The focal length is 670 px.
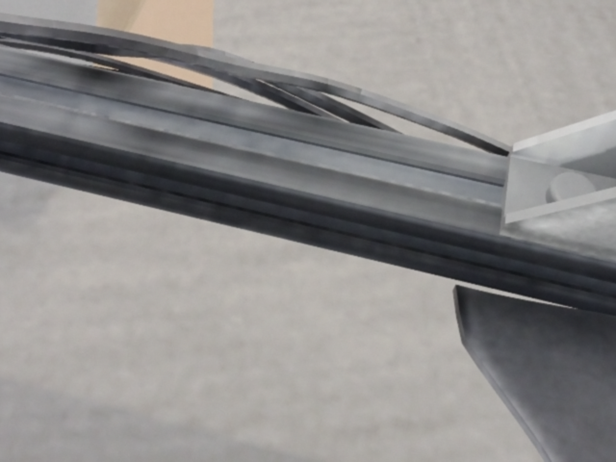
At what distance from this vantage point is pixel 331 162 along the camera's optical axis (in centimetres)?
14.1

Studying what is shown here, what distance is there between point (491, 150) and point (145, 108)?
0.074m

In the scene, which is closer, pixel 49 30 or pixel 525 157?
pixel 49 30

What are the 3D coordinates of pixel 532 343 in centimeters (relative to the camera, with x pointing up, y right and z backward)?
(-2.3, 4.5, -13.6)

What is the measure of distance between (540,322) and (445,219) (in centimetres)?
3.2

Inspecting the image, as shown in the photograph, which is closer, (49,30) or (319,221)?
(49,30)

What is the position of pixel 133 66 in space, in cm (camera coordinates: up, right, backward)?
(3.7, -3.9, -15.1)

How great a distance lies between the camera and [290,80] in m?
0.137

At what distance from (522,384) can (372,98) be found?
65 millimetres

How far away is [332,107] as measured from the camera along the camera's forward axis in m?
0.145

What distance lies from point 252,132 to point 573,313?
7.7 cm

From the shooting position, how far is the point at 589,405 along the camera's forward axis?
128mm

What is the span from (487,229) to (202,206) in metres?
0.059

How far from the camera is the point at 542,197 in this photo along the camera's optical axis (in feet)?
0.420

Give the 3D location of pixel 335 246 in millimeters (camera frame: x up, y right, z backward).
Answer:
(-3, 6, -144)

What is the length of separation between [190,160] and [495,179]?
0.198 ft

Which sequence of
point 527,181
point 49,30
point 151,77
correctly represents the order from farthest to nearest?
point 151,77 → point 527,181 → point 49,30

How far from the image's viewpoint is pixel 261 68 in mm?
132

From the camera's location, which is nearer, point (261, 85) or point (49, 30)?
point (49, 30)

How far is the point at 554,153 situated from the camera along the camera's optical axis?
0.129 m

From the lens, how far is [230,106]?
0.140 meters

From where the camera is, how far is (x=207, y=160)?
0.133 metres

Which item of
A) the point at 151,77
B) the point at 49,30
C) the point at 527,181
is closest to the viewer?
the point at 49,30
